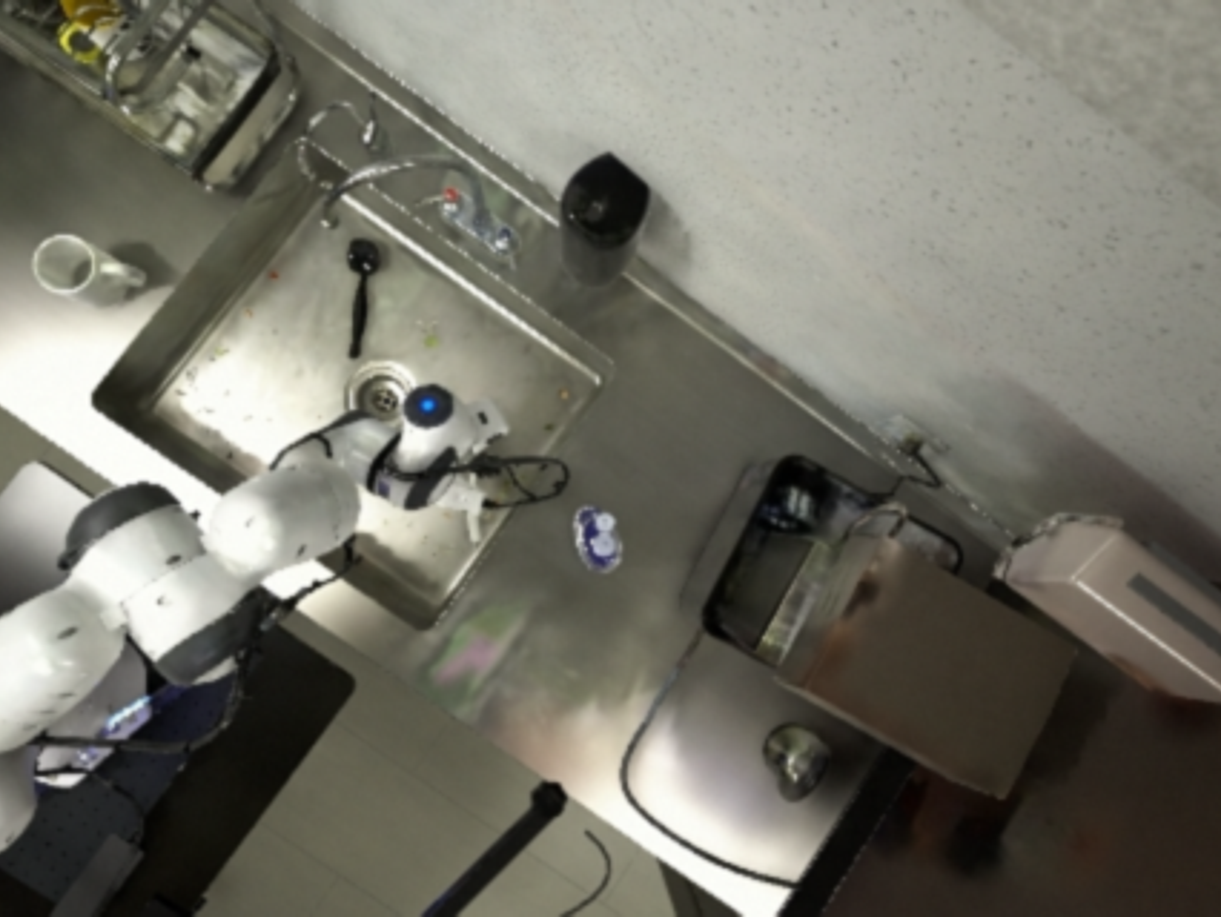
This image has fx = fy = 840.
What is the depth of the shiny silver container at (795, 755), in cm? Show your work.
Physical size ≈ 8.7 cm
Edges: (777, 776), (816, 736)
Apparent size = √((816 - 777)² + (776 - 736)²) = 56 px
Distance = focal length × physical size / apparent size = 840 × 8.7 / 56 = 130.5 cm
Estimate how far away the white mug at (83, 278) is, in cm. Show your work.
Physical size ≈ 8.1 cm
Edges: (73, 300), (98, 249)
Apparent size = √((98 - 73)² + (300 - 249)²) = 57 px
Distance = focal length × physical size / apparent size = 840 × 8.1 / 57 = 119.4 cm
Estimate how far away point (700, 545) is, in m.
1.385
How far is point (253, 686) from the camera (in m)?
1.291
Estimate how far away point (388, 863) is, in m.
2.145
